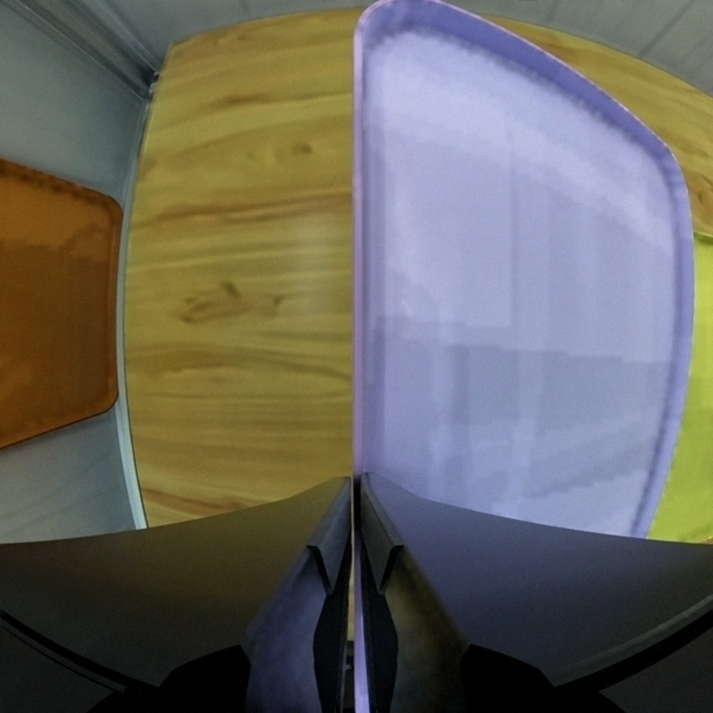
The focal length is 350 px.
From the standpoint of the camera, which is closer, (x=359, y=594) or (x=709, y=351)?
(x=359, y=594)

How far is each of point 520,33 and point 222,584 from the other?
390mm

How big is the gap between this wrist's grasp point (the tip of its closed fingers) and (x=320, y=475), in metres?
0.18

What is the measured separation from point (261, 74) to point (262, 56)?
22 millimetres

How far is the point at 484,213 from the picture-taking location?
3.78 inches

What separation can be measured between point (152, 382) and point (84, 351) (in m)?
0.10

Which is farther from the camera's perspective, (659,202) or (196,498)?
(196,498)

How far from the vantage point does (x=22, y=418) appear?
194 mm

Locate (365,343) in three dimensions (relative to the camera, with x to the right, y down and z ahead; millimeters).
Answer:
(2, -3, 89)

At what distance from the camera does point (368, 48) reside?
7.6 centimetres

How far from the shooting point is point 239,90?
0.23m

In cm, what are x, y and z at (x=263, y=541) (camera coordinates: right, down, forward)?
(-0.8, 1.6, 2.8)

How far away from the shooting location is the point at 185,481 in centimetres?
26.8

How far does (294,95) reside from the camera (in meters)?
0.23

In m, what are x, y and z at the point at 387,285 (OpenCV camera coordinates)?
(0.008, -0.018, 0.089)

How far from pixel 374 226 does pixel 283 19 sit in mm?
314

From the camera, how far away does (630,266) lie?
0.417 feet

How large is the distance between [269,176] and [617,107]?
0.23 meters

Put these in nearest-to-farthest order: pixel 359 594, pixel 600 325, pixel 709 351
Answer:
1. pixel 359 594
2. pixel 600 325
3. pixel 709 351

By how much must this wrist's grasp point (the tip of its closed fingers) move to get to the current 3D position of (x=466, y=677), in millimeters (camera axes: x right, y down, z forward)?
(10, -6, -64)

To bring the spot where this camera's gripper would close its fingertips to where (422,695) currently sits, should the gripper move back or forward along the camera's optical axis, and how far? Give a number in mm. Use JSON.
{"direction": "back", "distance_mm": 71}

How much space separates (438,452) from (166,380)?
238mm

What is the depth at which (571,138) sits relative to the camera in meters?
0.11

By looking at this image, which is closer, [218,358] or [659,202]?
[659,202]

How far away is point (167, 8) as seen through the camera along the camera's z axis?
0.18m

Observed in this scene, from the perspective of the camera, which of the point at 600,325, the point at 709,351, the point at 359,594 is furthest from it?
the point at 709,351

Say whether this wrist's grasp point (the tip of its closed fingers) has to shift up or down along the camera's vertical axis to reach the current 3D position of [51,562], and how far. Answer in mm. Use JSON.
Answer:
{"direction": "up", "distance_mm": 22}
